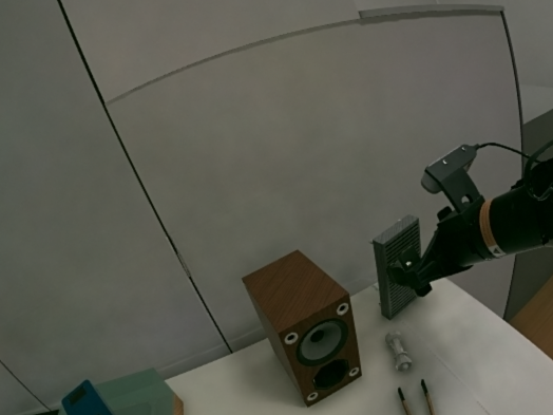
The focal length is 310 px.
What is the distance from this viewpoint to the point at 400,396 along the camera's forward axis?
0.31m

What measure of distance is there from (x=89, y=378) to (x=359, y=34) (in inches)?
28.50

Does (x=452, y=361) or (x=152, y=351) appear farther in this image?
(x=152, y=351)

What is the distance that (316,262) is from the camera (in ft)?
1.65

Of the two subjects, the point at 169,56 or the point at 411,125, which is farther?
the point at 411,125

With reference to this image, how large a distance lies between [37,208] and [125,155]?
5.64 inches

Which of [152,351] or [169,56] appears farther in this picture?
[152,351]

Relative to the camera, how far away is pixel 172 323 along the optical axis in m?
0.45

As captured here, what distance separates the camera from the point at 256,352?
458 millimetres

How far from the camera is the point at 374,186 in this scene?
50.2cm

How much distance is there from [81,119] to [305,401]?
45.1 cm

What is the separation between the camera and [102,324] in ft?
1.32

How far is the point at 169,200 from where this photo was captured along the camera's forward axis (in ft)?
1.29

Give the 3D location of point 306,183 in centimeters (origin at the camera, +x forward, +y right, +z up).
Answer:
(45.7, 4.4, 3.6)

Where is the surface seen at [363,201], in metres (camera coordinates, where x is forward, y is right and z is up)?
(0.502, 0.143, 0.012)

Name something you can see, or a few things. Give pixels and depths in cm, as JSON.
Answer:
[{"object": "speaker", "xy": [312, 345], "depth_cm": 32.4}, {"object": "record player", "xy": [157, 410], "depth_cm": 30.5}]

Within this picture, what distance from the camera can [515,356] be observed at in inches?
11.73

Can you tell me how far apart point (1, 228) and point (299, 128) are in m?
0.45
